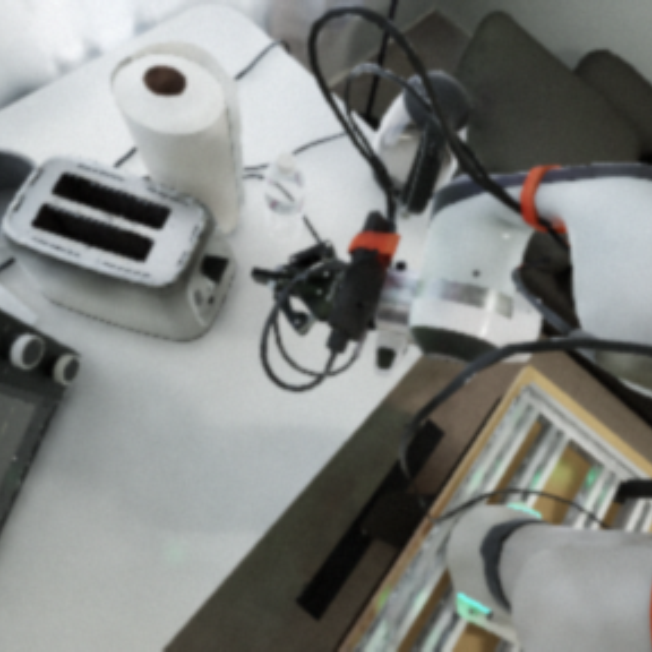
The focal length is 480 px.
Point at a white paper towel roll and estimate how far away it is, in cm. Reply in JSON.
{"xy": [195, 152], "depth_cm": 58.9}
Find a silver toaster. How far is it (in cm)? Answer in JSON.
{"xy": [78, 207], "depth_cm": 59.9}
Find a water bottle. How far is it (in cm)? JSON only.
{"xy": [286, 227], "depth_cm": 79.0}
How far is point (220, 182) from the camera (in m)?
0.675
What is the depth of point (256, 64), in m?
0.946
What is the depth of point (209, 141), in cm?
58.5
